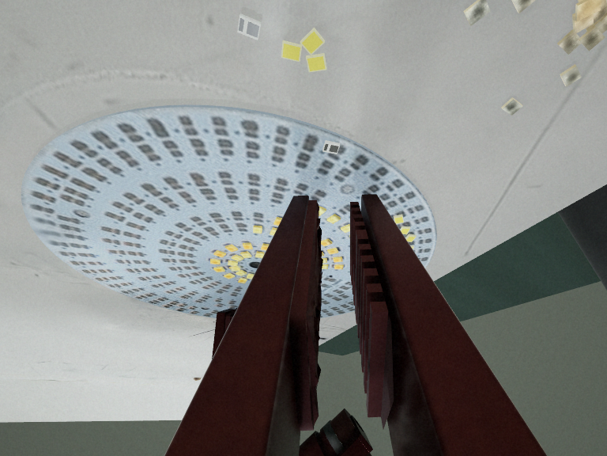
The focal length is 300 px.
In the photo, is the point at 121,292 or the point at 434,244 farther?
the point at 121,292

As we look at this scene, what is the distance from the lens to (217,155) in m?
0.078

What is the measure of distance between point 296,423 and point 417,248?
8.5 centimetres

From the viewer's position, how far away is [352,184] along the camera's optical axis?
0.276 feet

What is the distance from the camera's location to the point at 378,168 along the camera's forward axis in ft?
0.258

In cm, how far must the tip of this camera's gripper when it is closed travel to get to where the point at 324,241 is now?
2.9

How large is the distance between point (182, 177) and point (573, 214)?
49.7cm

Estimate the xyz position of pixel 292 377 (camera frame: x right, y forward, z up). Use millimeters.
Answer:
(-1, 38, -19)

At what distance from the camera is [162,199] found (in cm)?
9.4

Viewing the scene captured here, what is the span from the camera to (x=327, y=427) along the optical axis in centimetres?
47.3

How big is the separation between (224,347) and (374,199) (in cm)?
4.9

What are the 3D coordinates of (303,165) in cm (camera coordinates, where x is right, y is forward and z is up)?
(0.1, 7.9, 1.6)

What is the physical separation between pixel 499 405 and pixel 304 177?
0.068m

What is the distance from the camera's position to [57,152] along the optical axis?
0.081 m

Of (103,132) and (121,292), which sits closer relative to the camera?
(103,132)

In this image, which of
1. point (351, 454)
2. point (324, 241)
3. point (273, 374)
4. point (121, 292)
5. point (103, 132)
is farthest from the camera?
point (351, 454)

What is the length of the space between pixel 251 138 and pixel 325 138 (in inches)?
0.67

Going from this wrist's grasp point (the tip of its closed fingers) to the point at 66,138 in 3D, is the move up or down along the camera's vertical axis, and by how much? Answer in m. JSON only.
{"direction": "up", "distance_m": 0.022}

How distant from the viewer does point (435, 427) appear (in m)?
0.023

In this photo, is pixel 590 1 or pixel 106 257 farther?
pixel 106 257

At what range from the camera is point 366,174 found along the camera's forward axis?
8.1 centimetres

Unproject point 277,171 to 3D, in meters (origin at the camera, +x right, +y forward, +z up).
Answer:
(-0.006, 0.082, 0.015)

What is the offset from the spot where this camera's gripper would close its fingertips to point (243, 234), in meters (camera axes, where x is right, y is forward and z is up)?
(-0.029, 0.028, 0.000)

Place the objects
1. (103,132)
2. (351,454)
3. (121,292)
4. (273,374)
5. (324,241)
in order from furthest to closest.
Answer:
1. (351,454)
2. (121,292)
3. (324,241)
4. (103,132)
5. (273,374)

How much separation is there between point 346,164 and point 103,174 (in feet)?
0.206

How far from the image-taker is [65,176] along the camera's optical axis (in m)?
0.088

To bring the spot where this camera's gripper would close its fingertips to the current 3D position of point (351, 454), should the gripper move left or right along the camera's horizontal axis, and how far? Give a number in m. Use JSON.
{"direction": "right", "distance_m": 0.062}
